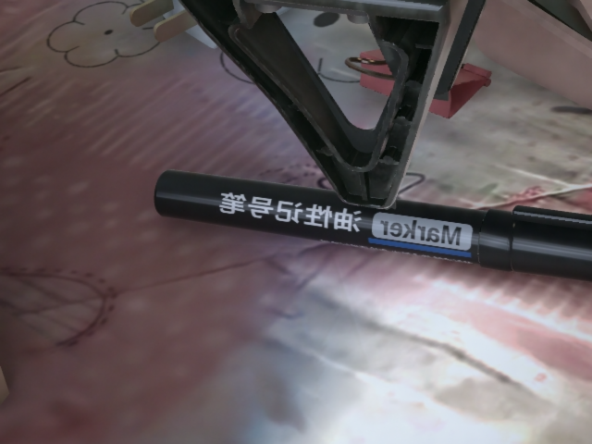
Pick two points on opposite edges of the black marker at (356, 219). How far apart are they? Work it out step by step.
Actual size ≈ 9.0 cm
Edges: (154, 191), (479, 237)
Apparent size = √((479 - 154)² + (237 - 191)²) = 328 px
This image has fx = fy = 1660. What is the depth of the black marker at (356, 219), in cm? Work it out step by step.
Distance = focal length · actual size / apparent size = 1660 · 9.0 / 328 = 45.5 cm
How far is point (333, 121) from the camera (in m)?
0.38
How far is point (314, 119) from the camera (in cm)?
37.7
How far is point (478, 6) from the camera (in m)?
0.41
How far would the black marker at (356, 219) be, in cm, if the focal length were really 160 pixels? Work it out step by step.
Distance = focal length · actual size / apparent size = 160 · 9.0 / 328 = 4.4 cm
